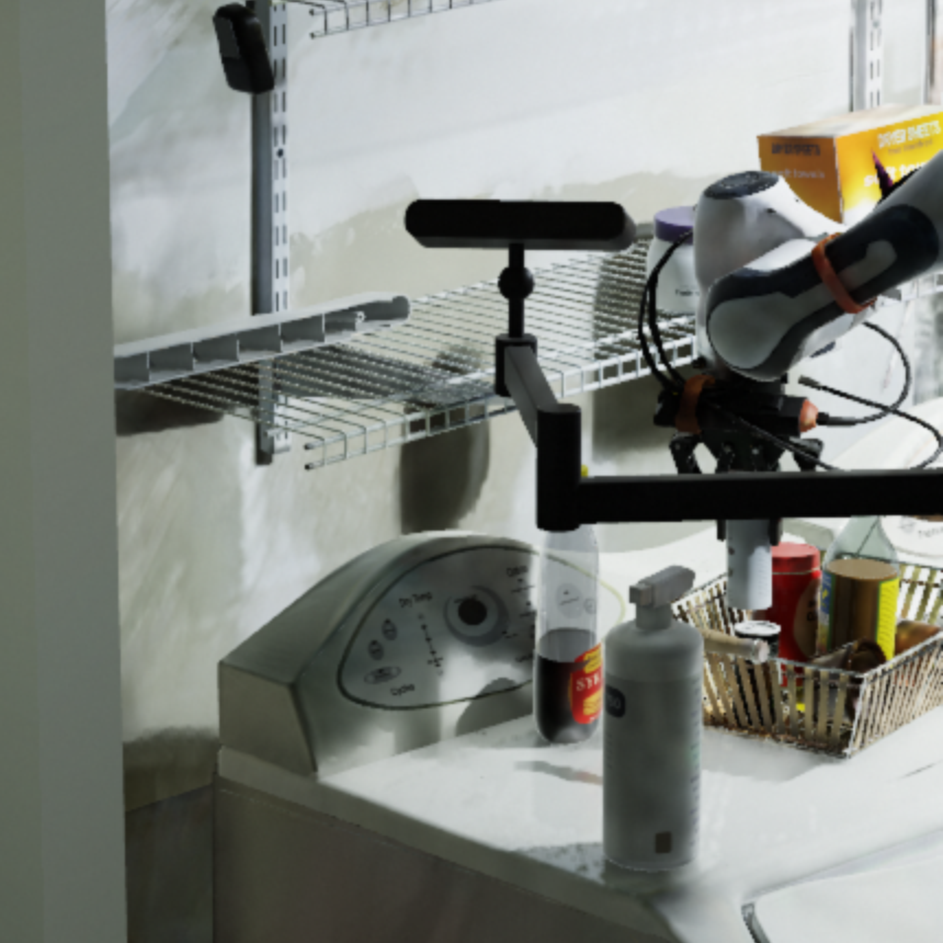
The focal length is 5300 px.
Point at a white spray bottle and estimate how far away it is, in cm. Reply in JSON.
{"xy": [641, 687], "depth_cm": 440.1}
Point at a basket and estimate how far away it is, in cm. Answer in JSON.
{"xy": [849, 748], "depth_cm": 470.4}
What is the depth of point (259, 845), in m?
4.757
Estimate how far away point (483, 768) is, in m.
4.708
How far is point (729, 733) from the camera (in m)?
4.783
